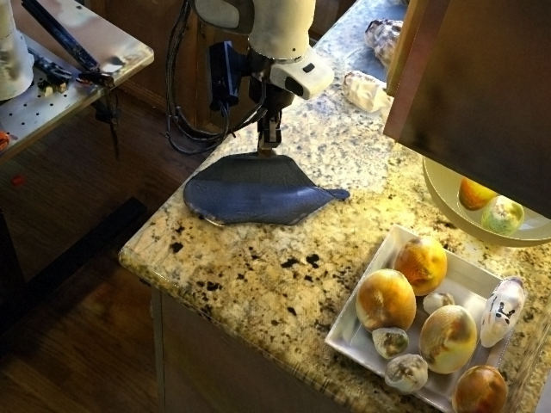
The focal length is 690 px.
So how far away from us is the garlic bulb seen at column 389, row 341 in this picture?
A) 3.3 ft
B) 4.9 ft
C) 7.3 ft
A)

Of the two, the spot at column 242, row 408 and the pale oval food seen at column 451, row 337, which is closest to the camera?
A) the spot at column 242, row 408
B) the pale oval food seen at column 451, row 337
B)

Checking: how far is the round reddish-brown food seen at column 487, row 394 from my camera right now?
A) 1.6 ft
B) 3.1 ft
B)

